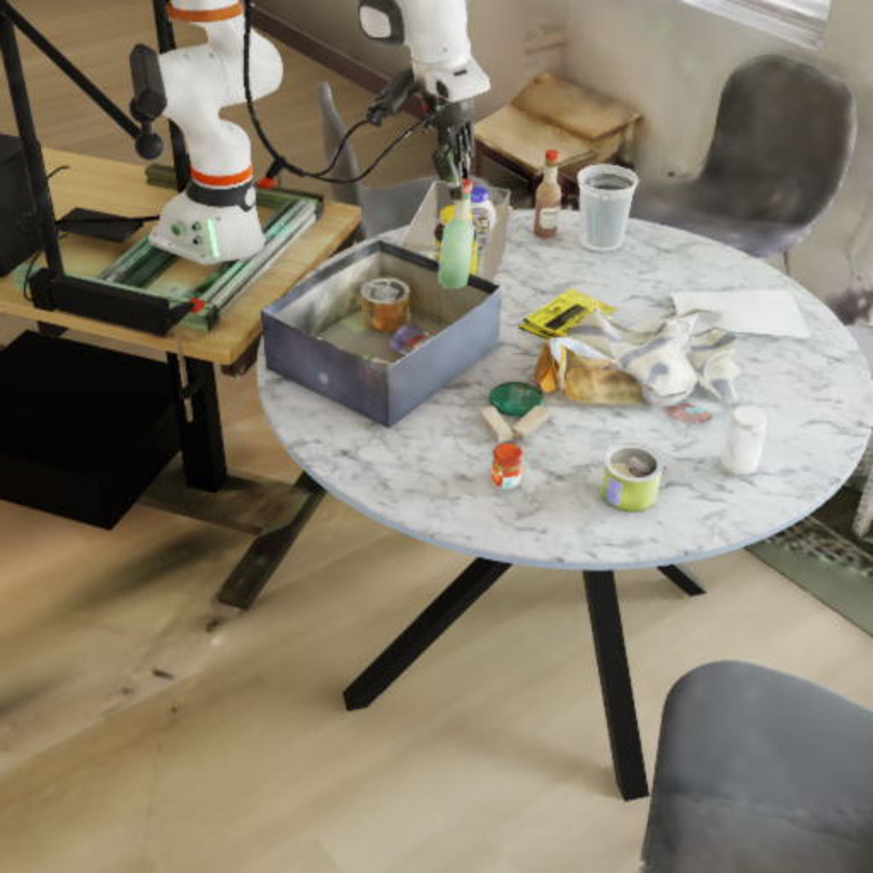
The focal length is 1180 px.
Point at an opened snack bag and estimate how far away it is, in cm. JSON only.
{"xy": [566, 365], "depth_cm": 193.0}
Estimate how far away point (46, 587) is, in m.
2.602
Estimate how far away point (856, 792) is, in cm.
171.1
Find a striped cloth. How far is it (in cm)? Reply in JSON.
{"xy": [703, 362], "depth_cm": 194.3}
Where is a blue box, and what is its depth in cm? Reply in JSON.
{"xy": [324, 319], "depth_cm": 206.0}
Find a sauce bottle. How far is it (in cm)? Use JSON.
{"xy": [548, 225], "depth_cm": 232.8}
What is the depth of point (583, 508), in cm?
171.1
